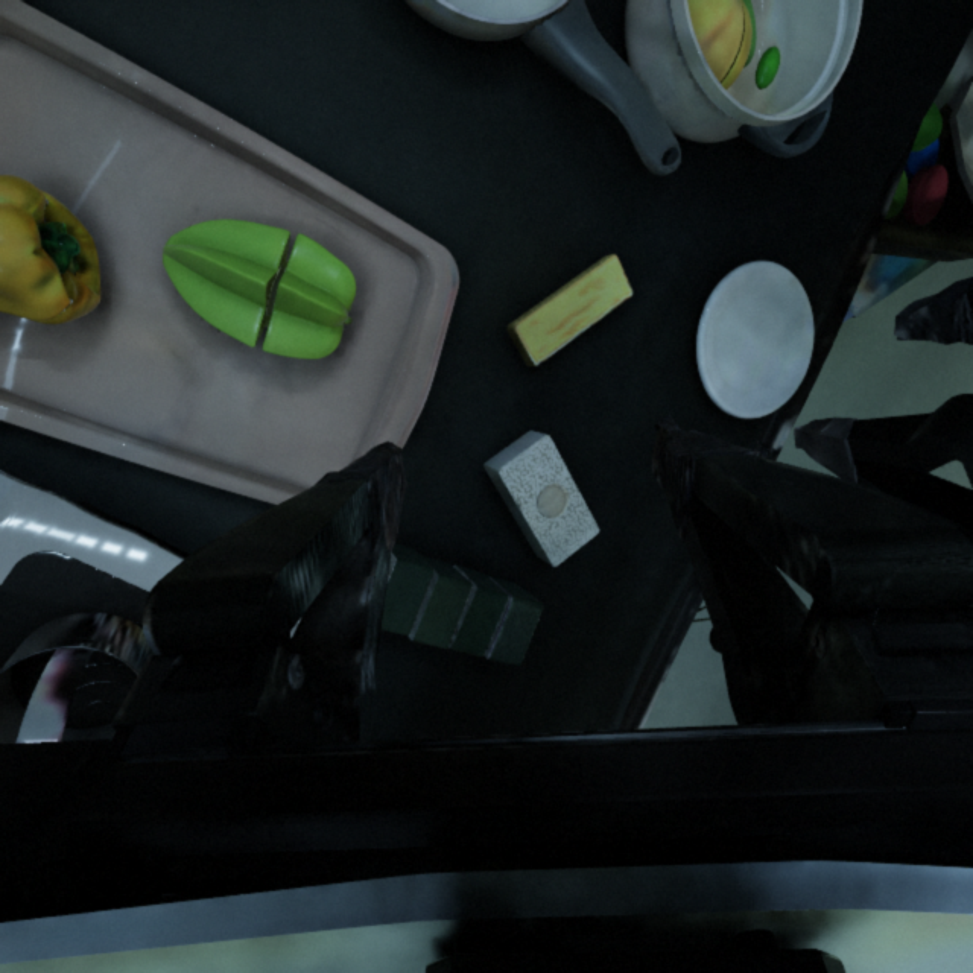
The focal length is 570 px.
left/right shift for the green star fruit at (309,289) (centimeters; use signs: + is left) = +8
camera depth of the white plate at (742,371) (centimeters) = 38
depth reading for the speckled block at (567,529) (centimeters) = 33
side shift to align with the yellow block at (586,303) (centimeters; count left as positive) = -4
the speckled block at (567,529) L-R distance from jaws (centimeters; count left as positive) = -4
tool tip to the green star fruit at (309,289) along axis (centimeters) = 11
